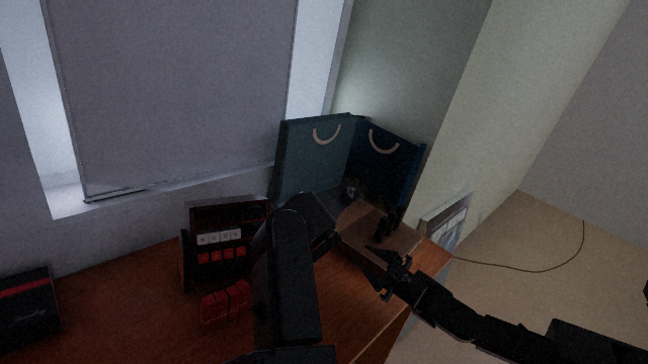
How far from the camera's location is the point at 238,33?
2.305ft

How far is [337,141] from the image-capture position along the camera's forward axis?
100.7 cm

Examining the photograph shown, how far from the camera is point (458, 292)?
187.8 cm

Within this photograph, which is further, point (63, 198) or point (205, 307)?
point (63, 198)

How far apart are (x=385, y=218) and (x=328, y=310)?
11.11 inches

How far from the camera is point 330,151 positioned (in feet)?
3.30

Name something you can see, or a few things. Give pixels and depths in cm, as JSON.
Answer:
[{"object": "blue gray paper bag", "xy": [304, 140], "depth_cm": 89.0}, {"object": "dark wooden rack", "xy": [222, 214], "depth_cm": 69.9}]

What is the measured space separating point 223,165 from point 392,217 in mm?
483

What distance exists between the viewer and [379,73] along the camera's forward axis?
1.01 m

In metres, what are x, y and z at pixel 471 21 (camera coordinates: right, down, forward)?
(0.375, -0.409, 0.794)

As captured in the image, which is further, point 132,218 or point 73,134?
point 132,218

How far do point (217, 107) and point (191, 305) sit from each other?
446 millimetres

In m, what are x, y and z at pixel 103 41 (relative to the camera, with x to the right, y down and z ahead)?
(-0.383, -0.244, 0.542)

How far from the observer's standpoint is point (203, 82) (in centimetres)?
69.5

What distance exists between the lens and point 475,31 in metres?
0.79

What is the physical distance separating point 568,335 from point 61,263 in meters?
0.94

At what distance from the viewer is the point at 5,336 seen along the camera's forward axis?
486mm

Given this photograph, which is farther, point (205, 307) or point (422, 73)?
point (422, 73)
